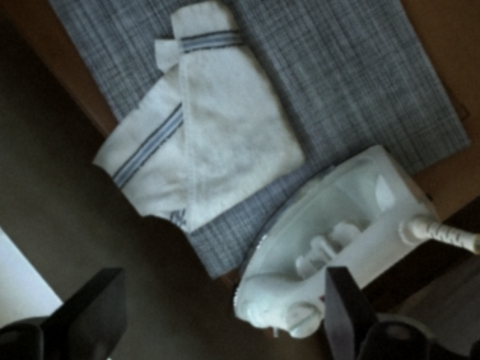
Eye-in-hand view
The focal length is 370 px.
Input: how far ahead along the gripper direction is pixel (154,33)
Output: About 293 mm
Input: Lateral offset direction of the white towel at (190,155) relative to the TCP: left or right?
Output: Left
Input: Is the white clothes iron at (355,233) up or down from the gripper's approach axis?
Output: Down
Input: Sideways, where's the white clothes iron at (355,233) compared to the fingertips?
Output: Right 103 mm
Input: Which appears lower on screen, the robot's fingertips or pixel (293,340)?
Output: Pixel (293,340)
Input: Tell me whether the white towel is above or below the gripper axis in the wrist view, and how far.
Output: Up 20 mm
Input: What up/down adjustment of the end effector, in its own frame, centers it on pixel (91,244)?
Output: Down 77 mm
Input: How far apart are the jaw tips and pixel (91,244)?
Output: About 330 mm
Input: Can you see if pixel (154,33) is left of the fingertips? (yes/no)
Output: Yes
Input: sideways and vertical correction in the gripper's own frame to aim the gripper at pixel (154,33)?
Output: Left 105 mm and up 154 mm
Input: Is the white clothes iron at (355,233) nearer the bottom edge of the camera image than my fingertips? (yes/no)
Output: No
